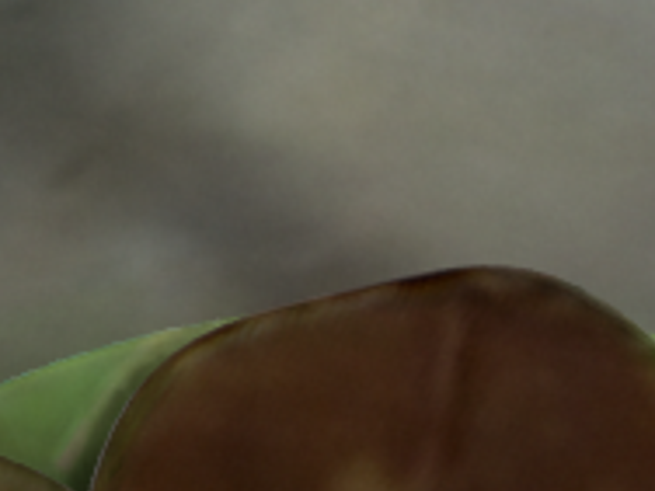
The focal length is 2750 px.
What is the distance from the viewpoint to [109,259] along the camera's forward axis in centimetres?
40.2

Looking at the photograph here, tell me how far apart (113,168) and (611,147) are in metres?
0.075

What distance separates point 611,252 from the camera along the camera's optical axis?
39.7 centimetres

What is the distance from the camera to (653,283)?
15.43 inches

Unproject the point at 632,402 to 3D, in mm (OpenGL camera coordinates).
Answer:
(37, -19, -338)

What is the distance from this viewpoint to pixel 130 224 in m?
0.407

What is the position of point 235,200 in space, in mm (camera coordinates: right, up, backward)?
(-14, 7, -409)

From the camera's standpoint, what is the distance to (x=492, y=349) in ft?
1.127

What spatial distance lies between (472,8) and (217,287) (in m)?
0.071

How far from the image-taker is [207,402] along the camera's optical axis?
13.50 inches

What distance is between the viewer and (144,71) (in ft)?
1.416

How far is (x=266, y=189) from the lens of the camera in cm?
41.1

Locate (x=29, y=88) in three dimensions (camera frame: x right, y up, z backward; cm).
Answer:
(-4.7, 2.5, -43.0)

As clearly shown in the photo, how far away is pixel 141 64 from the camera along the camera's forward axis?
43.3cm
